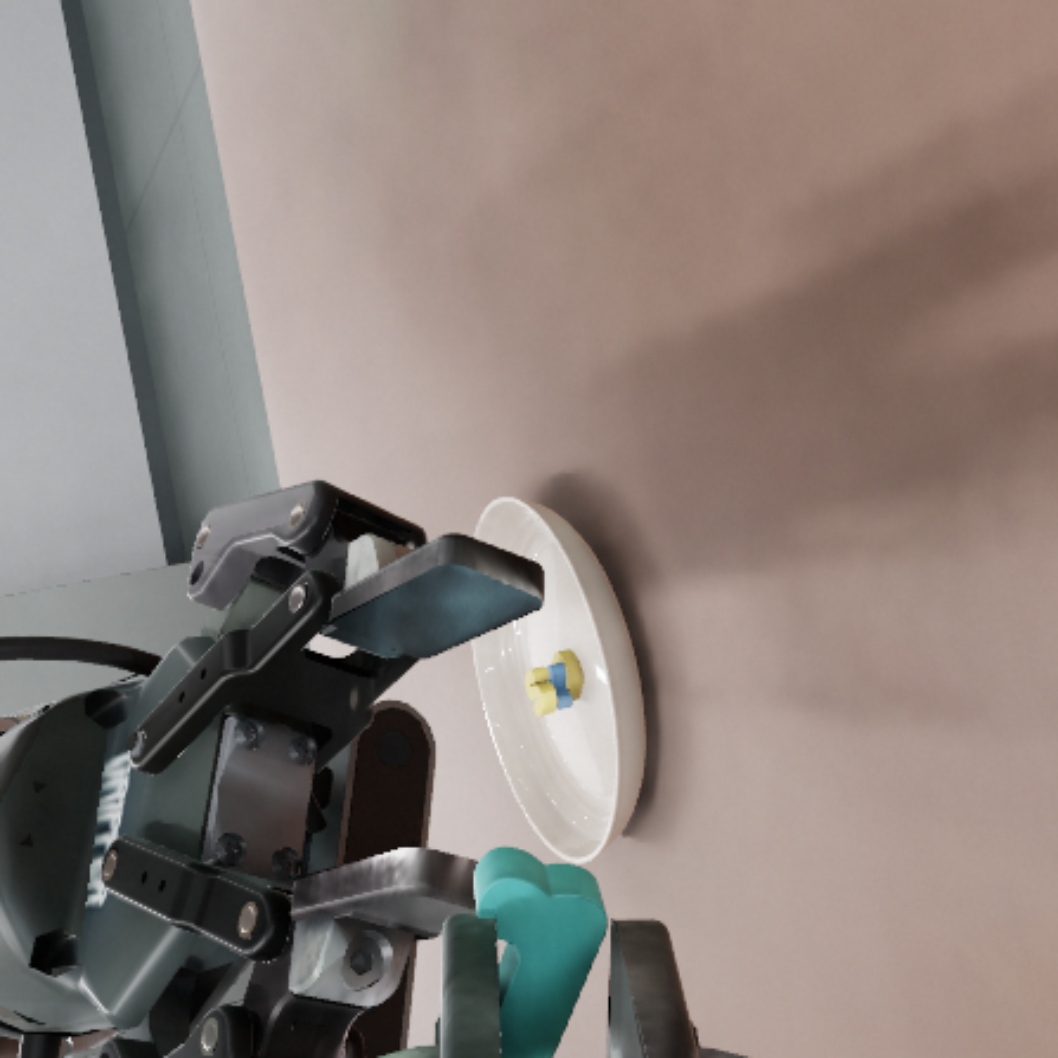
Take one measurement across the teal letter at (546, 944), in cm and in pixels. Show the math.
Real size ≈ 2.3 cm
Opposite edges: (532, 854), (562, 1036)
Apparent size = √((562 − 532)² + (1036 − 854)²) = 184 px
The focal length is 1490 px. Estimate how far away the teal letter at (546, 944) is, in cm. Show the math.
Distance = focal length × real size ÷ apparent size = 1490 × 2.3 ÷ 184 = 18.6 cm
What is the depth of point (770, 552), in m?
0.597
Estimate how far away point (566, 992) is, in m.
0.184
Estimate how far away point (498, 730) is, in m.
0.881
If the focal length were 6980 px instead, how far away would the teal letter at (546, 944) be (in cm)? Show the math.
Distance = focal length × real size ÷ apparent size = 6980 × 2.3 ÷ 184 = 87.2 cm
